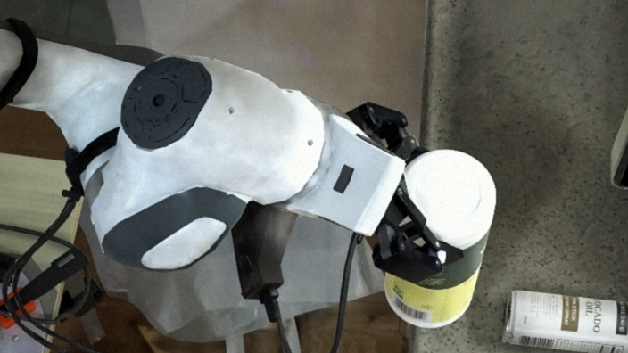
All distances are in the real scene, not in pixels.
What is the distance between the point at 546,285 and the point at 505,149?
15.6 cm

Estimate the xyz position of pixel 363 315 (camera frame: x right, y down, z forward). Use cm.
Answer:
(7.7, 21.6, 250.9)

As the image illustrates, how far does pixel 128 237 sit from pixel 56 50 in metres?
0.145

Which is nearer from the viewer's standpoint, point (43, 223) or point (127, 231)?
point (127, 231)

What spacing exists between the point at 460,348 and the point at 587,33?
38.9cm

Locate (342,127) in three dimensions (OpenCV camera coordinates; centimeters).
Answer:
(2.1, -3.7, 119.4)

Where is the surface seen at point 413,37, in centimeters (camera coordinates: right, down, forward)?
(13.3, -18.6, 216.1)

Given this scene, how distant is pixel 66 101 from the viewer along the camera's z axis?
121.0 centimetres

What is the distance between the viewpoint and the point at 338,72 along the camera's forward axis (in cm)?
226.3

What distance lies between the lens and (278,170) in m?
1.167

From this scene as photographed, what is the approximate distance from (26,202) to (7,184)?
30 mm

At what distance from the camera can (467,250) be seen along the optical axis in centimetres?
135.6

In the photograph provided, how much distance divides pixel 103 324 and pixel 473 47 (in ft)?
3.263

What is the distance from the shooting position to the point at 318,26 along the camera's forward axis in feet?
7.066

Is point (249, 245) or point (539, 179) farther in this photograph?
point (539, 179)

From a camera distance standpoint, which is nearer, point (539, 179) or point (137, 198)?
point (137, 198)

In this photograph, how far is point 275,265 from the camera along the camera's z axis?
1261mm

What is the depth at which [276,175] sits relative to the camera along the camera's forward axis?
3.835 feet

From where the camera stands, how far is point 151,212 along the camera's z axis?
3.784 ft

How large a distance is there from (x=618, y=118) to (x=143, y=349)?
104.2 centimetres

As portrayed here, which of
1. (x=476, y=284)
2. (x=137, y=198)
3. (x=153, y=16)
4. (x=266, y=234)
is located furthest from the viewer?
(x=153, y=16)

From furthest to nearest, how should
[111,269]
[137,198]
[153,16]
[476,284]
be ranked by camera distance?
[111,269], [153,16], [476,284], [137,198]

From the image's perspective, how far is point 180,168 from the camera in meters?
1.126
